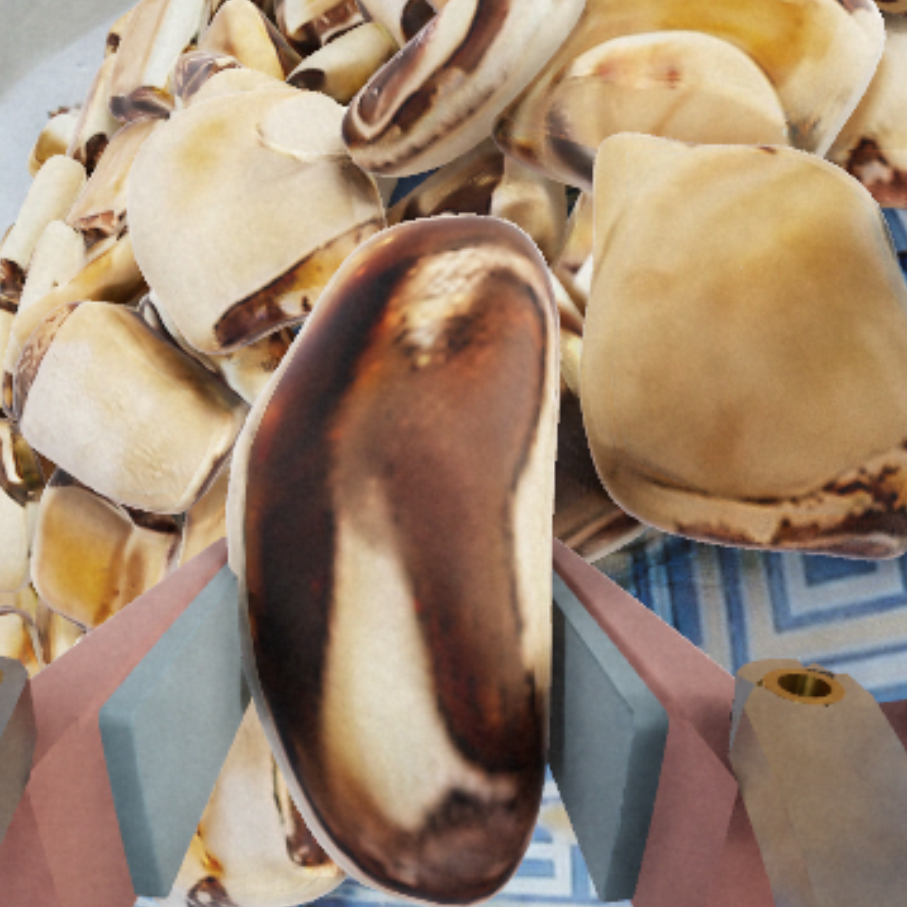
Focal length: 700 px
Q1. What's the distance between the gripper's fingertips and the golden pastry at [806, 368]? Round it.
A1. 13 cm in a straight line.

